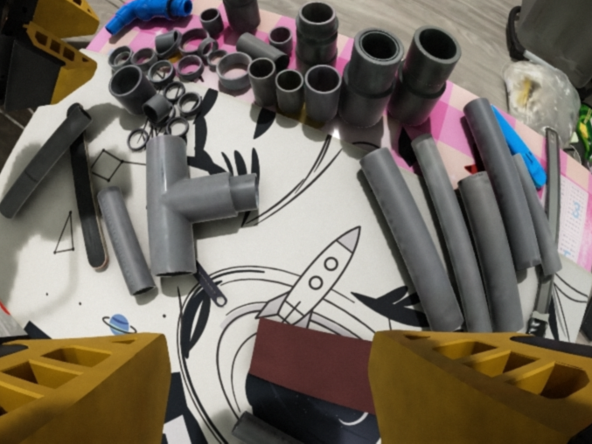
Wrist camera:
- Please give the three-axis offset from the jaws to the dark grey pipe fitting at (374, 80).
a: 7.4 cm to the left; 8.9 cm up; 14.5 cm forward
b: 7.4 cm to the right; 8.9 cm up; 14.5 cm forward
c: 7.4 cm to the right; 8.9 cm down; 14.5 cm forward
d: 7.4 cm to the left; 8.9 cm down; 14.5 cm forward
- b
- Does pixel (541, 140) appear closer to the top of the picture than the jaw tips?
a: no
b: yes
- b
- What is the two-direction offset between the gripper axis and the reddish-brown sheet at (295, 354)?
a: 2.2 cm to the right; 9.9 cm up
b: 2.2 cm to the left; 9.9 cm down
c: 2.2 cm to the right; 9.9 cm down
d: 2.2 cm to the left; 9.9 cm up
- c
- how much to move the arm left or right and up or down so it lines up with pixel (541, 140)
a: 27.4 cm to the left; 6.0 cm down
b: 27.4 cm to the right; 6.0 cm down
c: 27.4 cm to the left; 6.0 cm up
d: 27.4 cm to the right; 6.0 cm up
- d
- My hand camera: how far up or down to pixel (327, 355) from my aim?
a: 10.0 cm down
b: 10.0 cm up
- a
